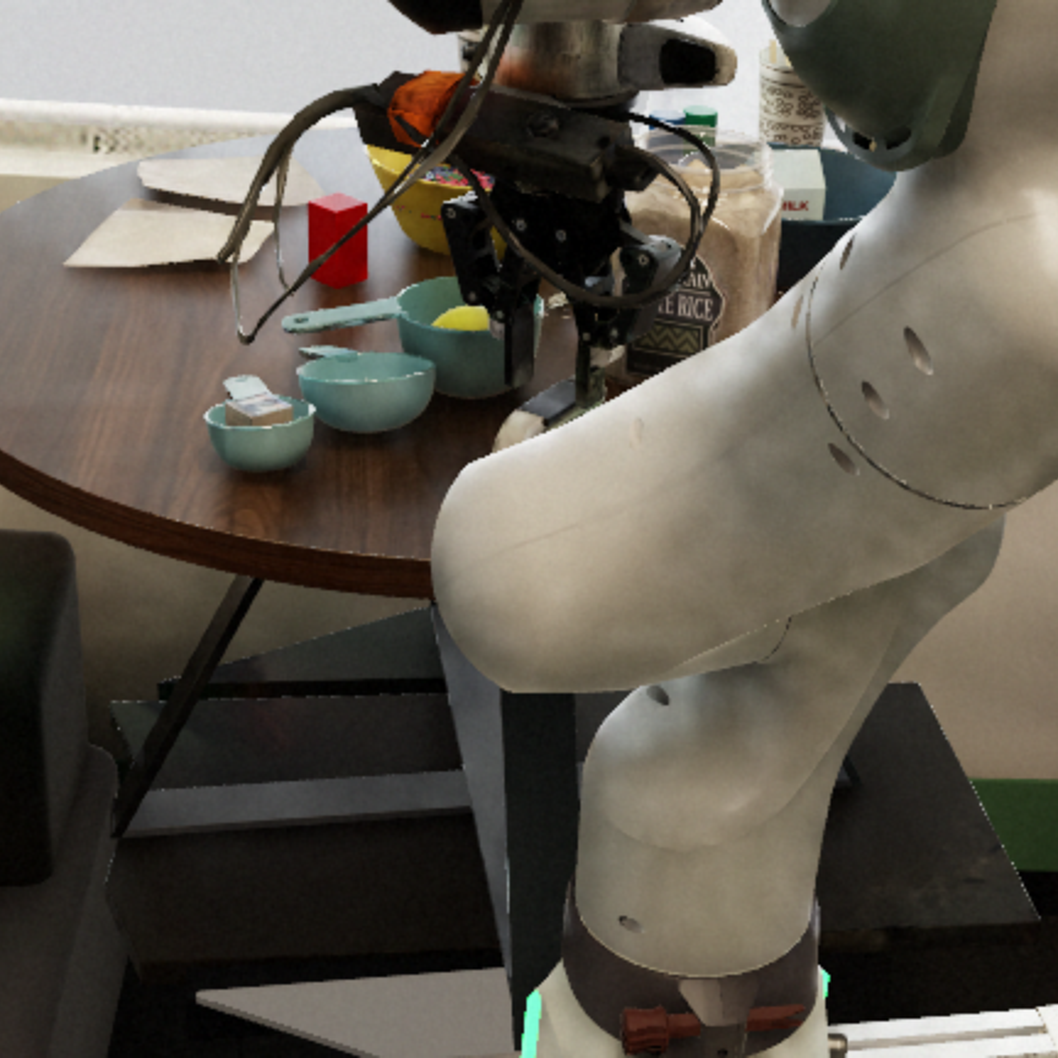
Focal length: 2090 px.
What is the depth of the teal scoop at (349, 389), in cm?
120.6
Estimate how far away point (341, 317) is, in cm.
128.0
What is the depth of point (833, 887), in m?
1.598
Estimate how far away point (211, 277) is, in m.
1.456
